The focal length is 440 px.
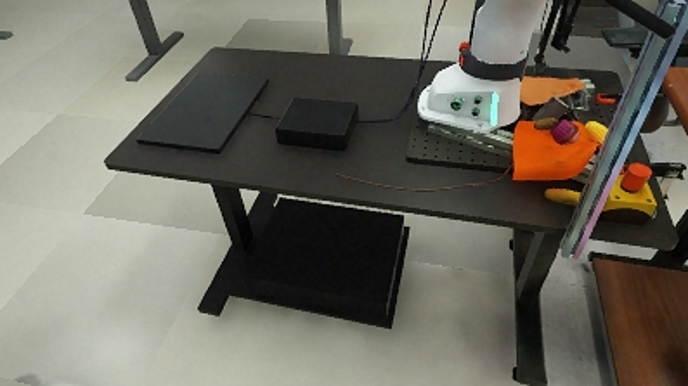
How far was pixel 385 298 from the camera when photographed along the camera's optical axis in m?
1.355

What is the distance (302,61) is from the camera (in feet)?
4.373

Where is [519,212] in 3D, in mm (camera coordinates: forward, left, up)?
(861, -329, -35)

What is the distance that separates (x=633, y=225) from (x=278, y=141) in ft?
2.415

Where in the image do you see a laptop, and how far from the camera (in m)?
(214, 118), 1.106 m

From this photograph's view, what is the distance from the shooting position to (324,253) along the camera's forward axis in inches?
58.51

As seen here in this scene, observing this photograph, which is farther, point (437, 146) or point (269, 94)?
point (269, 94)

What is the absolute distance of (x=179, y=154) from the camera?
1.036m

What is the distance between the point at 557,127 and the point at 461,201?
247mm

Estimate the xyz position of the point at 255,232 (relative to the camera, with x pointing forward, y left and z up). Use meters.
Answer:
(1.688, 0.351, -0.151)

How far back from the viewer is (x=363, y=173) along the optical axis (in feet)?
3.143

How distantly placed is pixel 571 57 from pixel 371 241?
1006 mm

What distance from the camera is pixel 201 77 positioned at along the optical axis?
1.262 metres

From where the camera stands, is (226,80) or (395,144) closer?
(395,144)

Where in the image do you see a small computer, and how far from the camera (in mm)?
(302, 128), 1002 mm

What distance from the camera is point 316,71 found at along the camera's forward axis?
1.283 meters

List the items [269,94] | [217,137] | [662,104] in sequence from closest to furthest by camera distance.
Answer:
[217,137] < [269,94] < [662,104]

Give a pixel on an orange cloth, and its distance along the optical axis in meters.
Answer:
(541,153), 0.869 meters

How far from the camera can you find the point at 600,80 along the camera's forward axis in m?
1.172

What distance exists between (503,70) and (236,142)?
616 mm
